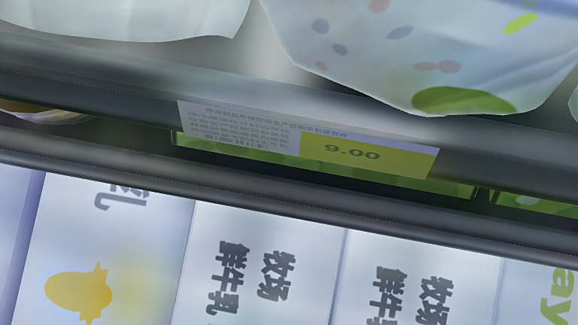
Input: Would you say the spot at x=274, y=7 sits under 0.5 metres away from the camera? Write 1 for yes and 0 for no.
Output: 1
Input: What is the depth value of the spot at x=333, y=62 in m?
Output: 0.299 metres
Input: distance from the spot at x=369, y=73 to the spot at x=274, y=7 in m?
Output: 0.035 metres
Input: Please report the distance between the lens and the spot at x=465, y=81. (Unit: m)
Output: 0.292 metres
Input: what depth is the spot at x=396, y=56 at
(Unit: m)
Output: 0.290 metres
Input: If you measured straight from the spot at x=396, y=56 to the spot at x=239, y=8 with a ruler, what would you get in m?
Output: 0.067 metres
